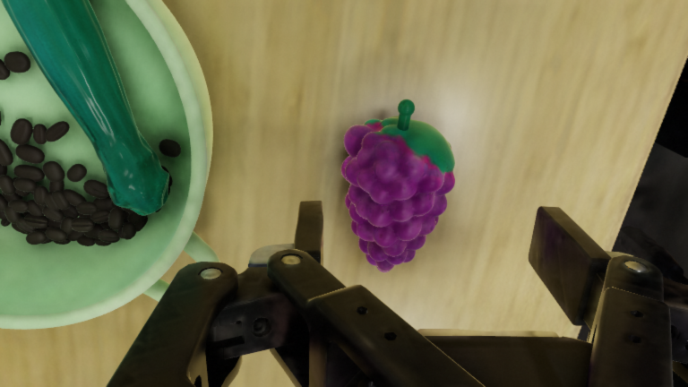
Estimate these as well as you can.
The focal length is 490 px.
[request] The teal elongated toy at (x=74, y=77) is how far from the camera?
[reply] 182 millimeters
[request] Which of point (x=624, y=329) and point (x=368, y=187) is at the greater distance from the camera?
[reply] point (x=368, y=187)
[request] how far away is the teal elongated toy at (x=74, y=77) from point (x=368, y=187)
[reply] 118 millimeters
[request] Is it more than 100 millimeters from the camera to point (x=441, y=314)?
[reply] yes
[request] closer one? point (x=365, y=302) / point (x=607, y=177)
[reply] point (x=365, y=302)
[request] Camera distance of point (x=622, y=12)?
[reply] 208 millimeters
